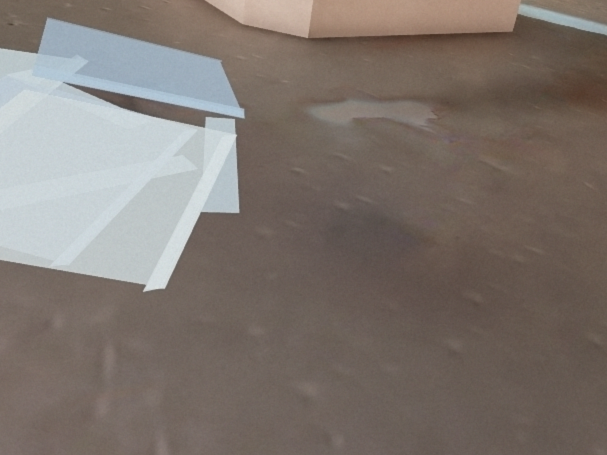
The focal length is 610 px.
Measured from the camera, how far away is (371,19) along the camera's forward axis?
18.8 cm

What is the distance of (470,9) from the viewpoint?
0.210 m

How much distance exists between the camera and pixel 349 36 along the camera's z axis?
0.613ft

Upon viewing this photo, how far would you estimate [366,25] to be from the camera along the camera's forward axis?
188 mm

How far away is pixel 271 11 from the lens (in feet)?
0.581

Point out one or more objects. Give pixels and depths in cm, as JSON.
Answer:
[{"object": "translucent blue sheet", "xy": [98, 59], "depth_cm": 12.4}]

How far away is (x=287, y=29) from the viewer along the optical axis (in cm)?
17.9
